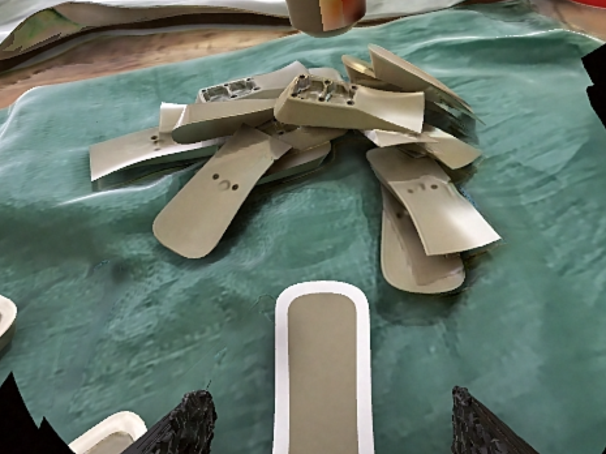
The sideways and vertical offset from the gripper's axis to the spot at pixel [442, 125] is 10 cm right and 6 cm up.
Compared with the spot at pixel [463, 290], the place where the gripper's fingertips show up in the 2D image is lower.
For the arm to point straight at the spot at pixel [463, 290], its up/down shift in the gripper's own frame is 2 cm down.
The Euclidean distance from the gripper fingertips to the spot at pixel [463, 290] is 12 cm.
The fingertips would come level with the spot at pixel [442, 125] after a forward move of 23 cm.
